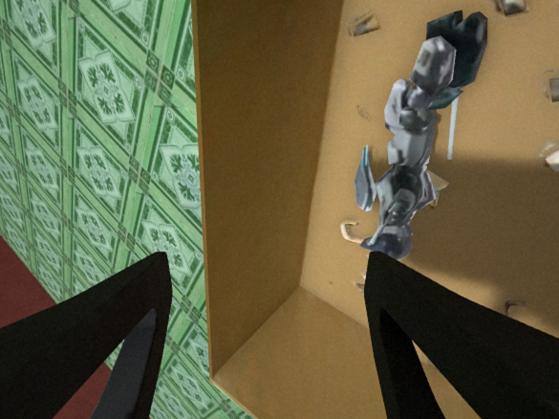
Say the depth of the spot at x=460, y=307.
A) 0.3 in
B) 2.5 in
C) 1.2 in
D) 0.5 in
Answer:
B) 2.5 in
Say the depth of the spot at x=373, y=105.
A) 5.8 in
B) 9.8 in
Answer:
B) 9.8 in
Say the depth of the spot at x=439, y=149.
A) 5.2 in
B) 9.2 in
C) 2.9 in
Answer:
B) 9.2 in
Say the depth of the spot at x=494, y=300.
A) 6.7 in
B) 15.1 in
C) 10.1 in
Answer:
C) 10.1 in
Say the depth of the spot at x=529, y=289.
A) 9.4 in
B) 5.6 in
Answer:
A) 9.4 in
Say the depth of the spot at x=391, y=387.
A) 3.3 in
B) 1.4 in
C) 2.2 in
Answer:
A) 3.3 in
